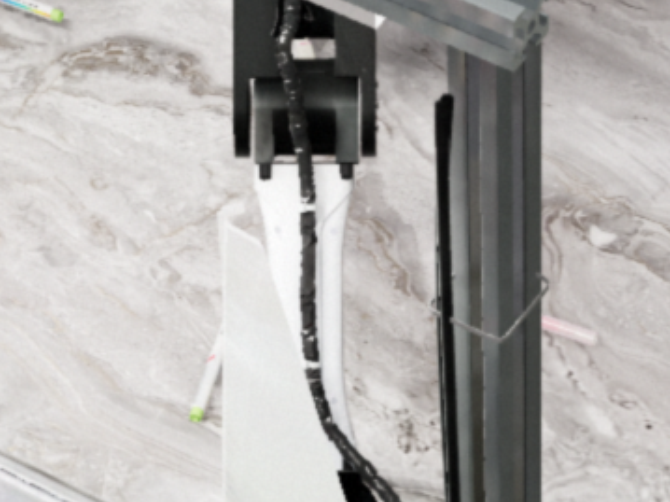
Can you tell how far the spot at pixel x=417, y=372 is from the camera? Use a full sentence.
From the lens, the spot at pixel x=417, y=372 is about 9 feet away.
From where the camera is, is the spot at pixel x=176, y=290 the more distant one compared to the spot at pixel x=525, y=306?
yes
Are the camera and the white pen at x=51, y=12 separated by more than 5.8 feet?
yes
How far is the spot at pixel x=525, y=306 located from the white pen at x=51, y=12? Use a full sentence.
A string stretched from the spot at pixel x=525, y=306 to the white pen at x=51, y=12 would measure 4 feet.
